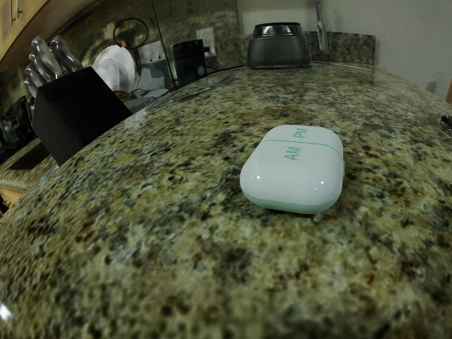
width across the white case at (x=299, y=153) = 4.1 centimeters.
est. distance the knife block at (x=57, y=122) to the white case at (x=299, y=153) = 35.9 centimeters.
